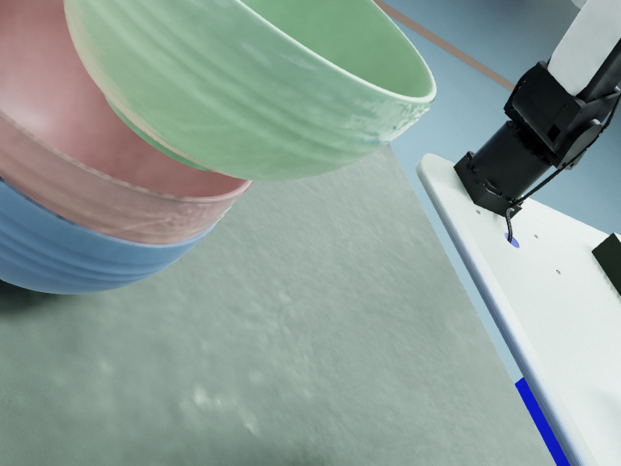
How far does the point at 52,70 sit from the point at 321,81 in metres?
0.21

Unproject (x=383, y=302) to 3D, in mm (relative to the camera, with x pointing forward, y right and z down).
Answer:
(616, 50, 48)

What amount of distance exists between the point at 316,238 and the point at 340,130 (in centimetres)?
32.8

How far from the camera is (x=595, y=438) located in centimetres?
68.4

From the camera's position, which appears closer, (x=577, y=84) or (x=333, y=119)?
(x=333, y=119)

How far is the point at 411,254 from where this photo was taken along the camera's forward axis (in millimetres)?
700

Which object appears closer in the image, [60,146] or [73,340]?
[73,340]

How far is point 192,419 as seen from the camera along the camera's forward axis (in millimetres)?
416

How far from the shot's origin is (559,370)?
72.8cm

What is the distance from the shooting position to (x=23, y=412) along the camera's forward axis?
1.167 feet

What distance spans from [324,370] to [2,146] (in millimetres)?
251

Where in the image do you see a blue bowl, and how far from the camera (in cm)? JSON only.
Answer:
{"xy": [29, 258], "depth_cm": 34.6}

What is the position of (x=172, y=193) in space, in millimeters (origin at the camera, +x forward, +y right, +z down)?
(434, -66, -19)

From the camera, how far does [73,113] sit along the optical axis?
17.54 inches

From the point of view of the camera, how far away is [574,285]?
88.5 centimetres

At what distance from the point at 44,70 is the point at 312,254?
22.7cm

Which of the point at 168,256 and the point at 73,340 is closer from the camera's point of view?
the point at 168,256

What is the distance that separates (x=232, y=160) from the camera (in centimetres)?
30.2
